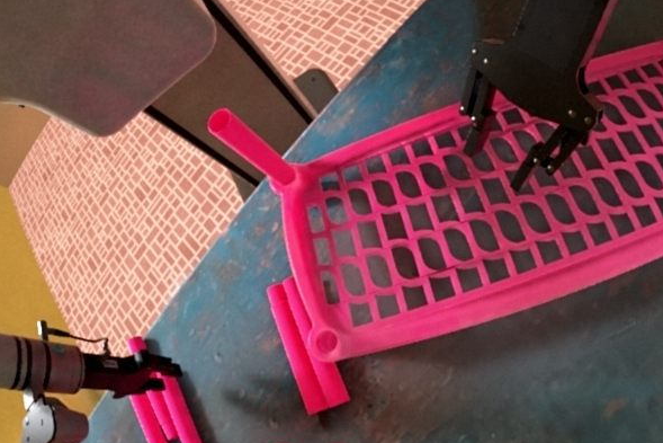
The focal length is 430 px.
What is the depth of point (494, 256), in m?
0.41
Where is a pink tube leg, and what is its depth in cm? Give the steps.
Pixel: (281, 311)
Edges: (273, 285), (318, 411)
Apparent size = √((318 − 273)² + (411 − 285)²) = 134 px
Real size ≈ 16.7 cm
Depth = focal length × real size ÷ apparent size = 430 × 16.7 ÷ 134 = 53.6 cm
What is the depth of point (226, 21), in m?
0.58
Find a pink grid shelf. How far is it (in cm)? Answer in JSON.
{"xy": [539, 285], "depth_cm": 38.6}
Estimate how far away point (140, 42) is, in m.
0.36
